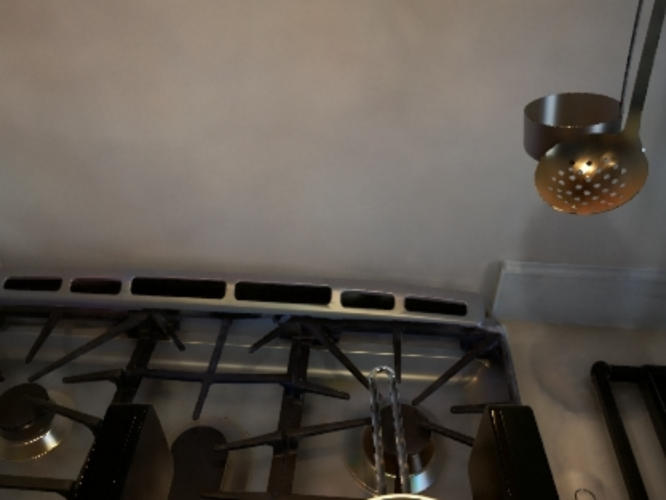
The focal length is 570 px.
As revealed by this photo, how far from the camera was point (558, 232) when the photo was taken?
0.767m

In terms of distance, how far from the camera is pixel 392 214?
772 mm

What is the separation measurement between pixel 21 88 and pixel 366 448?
0.609 m

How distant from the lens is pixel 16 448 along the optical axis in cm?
71.1

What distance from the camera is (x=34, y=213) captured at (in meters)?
0.826

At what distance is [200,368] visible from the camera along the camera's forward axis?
819 mm

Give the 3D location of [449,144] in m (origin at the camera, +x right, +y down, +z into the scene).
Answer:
(0.143, -0.129, 0.699)

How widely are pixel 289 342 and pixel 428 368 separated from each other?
0.199 metres

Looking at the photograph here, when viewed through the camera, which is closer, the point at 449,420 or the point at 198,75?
the point at 198,75

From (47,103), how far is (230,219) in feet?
0.880

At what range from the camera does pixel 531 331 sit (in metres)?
0.828

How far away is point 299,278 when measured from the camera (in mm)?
810

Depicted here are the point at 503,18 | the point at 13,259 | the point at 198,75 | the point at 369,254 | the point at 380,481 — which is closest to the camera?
the point at 380,481

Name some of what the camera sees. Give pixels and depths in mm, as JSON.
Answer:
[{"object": "metal skimmer", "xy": [575, 149], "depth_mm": 433}, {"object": "metal ladle", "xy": [575, 107], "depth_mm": 491}, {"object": "metal saucepan", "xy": [382, 489], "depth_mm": 501}]

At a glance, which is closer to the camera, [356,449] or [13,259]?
[356,449]

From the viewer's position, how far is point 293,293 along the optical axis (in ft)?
2.621

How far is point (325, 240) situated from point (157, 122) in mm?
271

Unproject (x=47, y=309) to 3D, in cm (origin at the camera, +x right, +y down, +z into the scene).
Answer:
(-40.1, 8.3, 80.7)
